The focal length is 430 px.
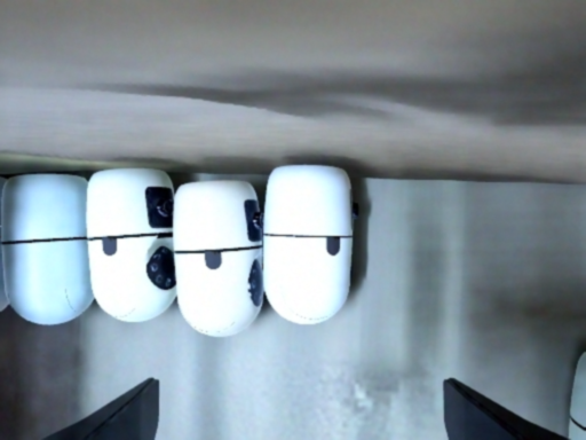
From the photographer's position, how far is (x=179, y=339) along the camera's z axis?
379mm

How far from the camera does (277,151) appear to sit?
31.9 cm

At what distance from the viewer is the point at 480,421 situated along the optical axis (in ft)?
0.30

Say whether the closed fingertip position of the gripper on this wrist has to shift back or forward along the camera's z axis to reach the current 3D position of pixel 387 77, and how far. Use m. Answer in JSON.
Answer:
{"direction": "back", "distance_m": 0.052}

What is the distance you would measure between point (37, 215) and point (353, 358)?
0.896ft

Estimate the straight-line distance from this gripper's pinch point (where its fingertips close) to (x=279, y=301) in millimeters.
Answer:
199

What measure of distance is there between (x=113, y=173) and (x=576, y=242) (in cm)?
37.2

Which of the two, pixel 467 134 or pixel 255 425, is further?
pixel 255 425

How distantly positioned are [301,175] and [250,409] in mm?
211

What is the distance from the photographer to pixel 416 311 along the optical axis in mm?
363

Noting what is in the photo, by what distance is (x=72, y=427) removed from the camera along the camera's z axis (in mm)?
82

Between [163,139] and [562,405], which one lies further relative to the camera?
[562,405]

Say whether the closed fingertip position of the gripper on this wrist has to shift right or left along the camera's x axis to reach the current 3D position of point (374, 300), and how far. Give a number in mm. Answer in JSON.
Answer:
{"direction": "right", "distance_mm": 68}

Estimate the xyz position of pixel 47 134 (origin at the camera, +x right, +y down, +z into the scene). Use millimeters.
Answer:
(-128, -44, 225)

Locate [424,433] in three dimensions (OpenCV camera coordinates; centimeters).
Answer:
(10.9, 17.8, 35.9)

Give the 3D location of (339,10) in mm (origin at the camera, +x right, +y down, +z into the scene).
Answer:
(3, -11, 23)

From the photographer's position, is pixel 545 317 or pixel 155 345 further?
pixel 155 345

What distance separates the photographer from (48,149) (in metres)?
0.28

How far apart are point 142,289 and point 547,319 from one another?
1.060 feet

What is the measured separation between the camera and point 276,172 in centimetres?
31.9

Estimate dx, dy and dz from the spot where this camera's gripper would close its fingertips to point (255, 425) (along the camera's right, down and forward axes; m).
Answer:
(-0.034, 0.130, 0.259)

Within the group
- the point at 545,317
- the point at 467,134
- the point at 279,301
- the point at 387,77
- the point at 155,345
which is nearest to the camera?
the point at 387,77

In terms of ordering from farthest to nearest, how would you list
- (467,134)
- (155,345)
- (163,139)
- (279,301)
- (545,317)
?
(155,345)
(545,317)
(279,301)
(163,139)
(467,134)

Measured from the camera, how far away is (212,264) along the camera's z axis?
307 millimetres

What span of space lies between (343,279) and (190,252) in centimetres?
11.3

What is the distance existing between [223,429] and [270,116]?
0.31 m

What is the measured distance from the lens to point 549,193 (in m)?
0.35
